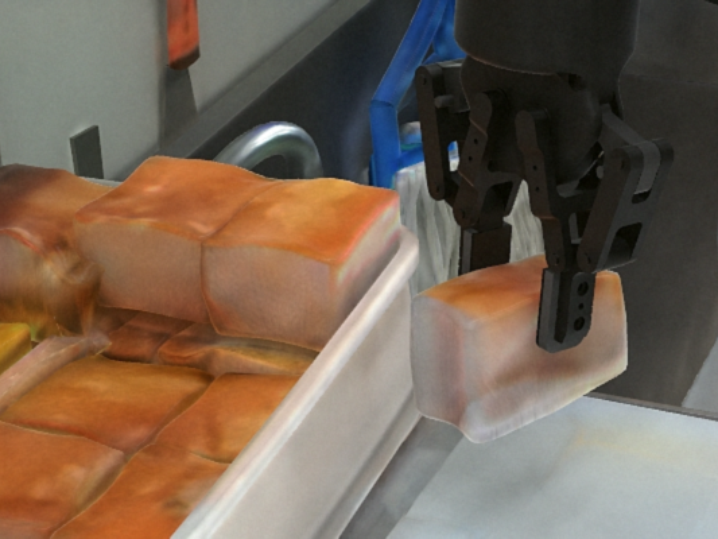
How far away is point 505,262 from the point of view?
36.70 inches

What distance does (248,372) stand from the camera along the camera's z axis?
1017 millimetres

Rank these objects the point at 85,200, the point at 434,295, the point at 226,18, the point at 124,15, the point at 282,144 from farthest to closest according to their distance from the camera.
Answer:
the point at 226,18, the point at 124,15, the point at 282,144, the point at 85,200, the point at 434,295

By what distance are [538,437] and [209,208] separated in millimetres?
193

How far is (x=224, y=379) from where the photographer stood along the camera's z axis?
1.01 metres

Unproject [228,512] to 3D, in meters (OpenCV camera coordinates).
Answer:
(-0.052, 0.097, 0.849)

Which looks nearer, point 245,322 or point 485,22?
point 485,22

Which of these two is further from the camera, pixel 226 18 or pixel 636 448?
pixel 226 18

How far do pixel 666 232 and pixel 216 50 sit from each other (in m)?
0.59

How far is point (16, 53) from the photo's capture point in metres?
1.20

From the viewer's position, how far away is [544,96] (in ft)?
2.82

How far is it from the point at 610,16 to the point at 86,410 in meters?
0.32

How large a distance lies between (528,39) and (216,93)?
0.63 metres

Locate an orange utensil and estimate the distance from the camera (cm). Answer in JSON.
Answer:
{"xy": [181, 43], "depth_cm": 134.2}

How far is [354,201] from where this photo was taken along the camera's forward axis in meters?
1.03

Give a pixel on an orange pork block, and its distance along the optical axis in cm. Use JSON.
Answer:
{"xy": [171, 205], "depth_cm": 103.2}

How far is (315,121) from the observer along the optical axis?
5.061 ft

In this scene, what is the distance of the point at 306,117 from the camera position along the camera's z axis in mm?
1526

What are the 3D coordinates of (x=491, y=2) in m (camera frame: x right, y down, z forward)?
(0.052, -0.105, 0.835)
